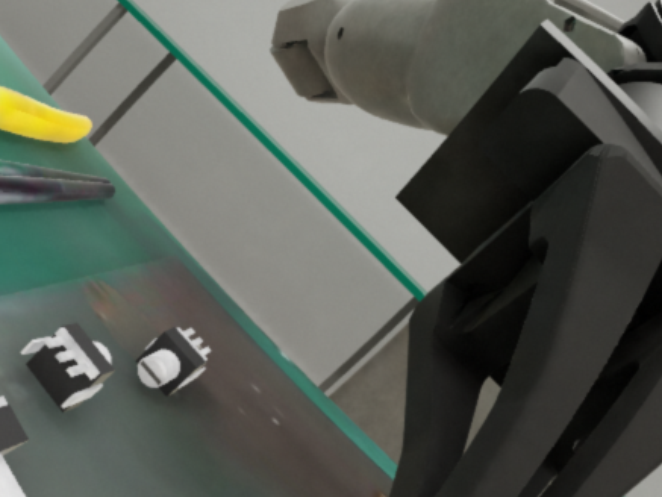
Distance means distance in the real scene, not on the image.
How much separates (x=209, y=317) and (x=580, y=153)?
0.373ft

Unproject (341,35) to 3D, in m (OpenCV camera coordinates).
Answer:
(0.010, -0.160, 0.443)

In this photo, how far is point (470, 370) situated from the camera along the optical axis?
0.419 ft

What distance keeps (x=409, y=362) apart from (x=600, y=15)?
20.2 cm

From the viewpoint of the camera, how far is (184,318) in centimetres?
15.9

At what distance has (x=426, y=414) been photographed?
110 mm

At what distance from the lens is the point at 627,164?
98 mm

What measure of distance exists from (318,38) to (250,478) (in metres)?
0.44

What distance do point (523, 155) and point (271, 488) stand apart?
0.276 ft

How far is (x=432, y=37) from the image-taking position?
32.3cm

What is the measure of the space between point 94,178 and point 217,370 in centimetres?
7.1

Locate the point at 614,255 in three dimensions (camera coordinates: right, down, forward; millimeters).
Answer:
(45, 2, 92)

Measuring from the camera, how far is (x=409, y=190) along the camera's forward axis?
16.4 centimetres

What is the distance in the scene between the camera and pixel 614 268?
9.1 cm

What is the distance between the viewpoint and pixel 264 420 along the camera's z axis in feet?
0.49

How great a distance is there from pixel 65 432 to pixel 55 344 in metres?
0.01

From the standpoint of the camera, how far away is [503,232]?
121 mm

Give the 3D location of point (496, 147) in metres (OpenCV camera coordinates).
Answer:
(0.033, -0.019, 0.117)
